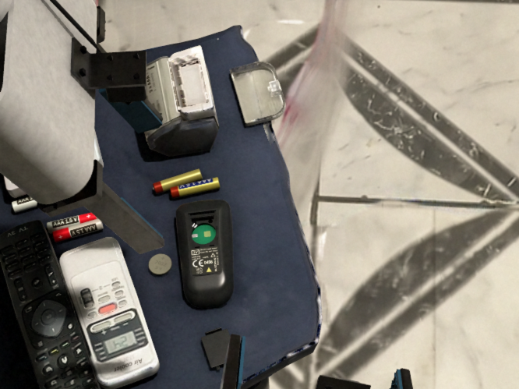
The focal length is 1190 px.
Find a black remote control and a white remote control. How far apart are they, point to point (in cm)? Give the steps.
Black remote control: at (28, 261), depth: about 98.7 cm
White remote control: at (84, 266), depth: about 98.6 cm
Gap in the image plane: about 4.7 cm
Depth gap = 98.7 - 98.6 = 0.1 cm
Distance = sqrt(gap in the image plane^2 + depth gap^2) = sqrt(4.7^2 + 0.1^2) = 4.7 cm
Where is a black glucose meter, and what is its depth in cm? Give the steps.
Pixel: (213, 235)
Opposite edges: (180, 255), (232, 252)
Apparent span = sqrt((232 - 180)^2 + (255 - 252)^2) = 52 px
True span: about 4.4 cm
Distance = focal length * true span / apparent span = 1190 * 4.4 / 52 = 100.7 cm
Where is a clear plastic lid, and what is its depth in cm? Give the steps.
Pixel: (262, 98)
Opposite edges: (237, 98), (280, 85)
Apparent span = sqrt((280 - 237)^2 + (98 - 85)^2) = 45 px
True span: about 4.0 cm
Distance = focal length * true span / apparent span = 1190 * 4.0 / 45 = 105.8 cm
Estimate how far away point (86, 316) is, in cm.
96.4
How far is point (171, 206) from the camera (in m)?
1.031
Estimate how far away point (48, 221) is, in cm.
103.3
